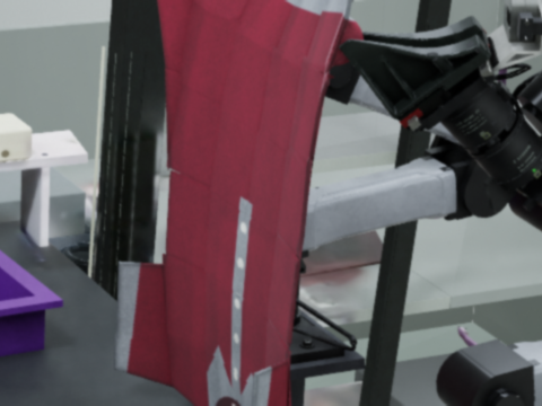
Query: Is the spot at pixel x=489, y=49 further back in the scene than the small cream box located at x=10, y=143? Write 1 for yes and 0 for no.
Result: 0
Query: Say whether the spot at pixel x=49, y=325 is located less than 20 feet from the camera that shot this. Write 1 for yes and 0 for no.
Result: 1
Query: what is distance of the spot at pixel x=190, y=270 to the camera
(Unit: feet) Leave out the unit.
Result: 8.3
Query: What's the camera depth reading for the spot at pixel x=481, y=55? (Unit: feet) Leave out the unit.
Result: 7.2
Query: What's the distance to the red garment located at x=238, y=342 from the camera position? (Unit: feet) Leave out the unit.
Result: 8.1
